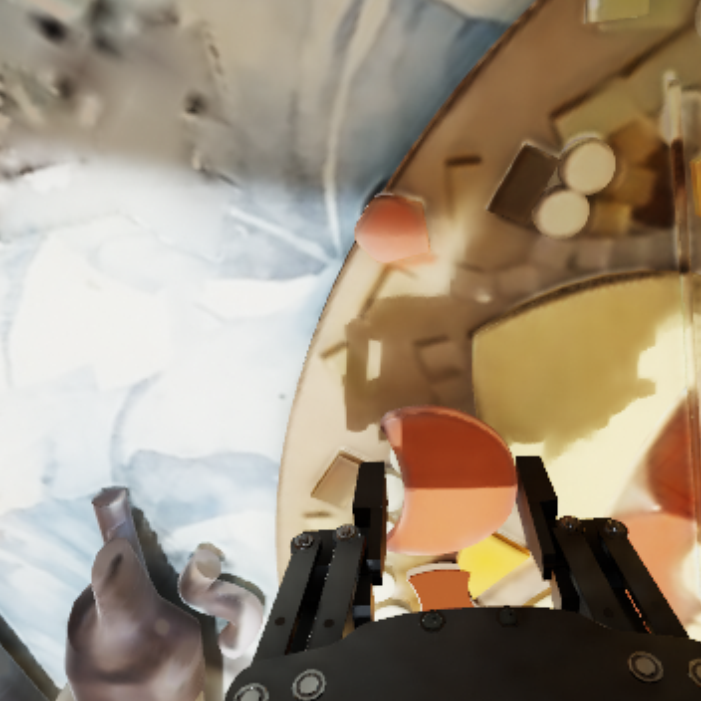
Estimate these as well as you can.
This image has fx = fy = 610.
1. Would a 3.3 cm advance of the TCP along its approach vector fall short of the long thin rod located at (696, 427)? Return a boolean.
False
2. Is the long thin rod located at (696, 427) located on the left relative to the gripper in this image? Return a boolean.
False
